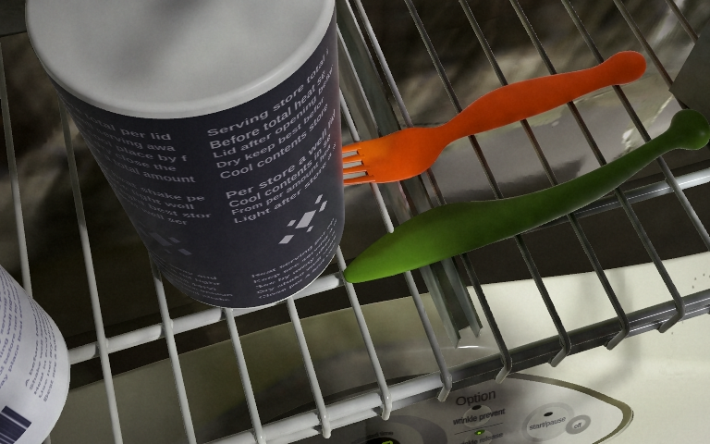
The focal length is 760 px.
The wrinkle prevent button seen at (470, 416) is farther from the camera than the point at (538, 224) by 6.8 in.
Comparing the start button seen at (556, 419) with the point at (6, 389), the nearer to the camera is the point at (6, 389).
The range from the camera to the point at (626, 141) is 35.9 in.
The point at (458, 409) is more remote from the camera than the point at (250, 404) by 7.6 in.
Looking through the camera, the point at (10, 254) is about 28.5 in away.
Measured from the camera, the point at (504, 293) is 19.5 in away.
